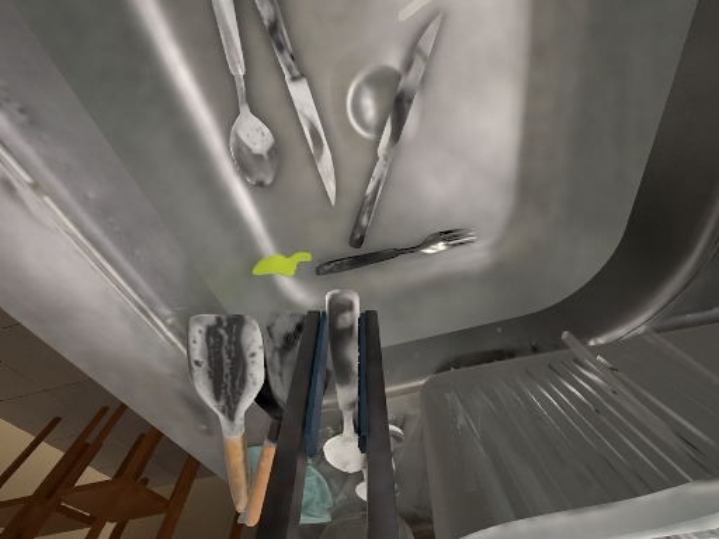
Work out which of the table knife at pixel (275, 23) and the silver spoon at pixel (247, 135) is closer to the camera. Answer in a sentence. -> The table knife is closer.
farther from camera: the spot at (264, 487) than the cooking utensil at pixel (232, 361)? Write 1 for yes and 0 for no. -> 1
Estimate the distance from the camera to the spot at (235, 340). Tell me briefly. -> Somewhere near 7.4in.
is the spot at (528, 316) further away than 6in from cam
Write 1 for yes and 0 for no. -> 1
Give the range difference of the spot at (315, 497) relative to the spot at (627, 299). Tell me briefly. -> Something like 4.2in.
Tell me the distance from the camera to the spot at (708, 235). Tell me briefly. -> Looks like 6.6in.
What depth would a depth sensor at the camera report for the spot at (188, 330)? Answer in a sentence. -> The spot at (188, 330) sits about 7.2in away.
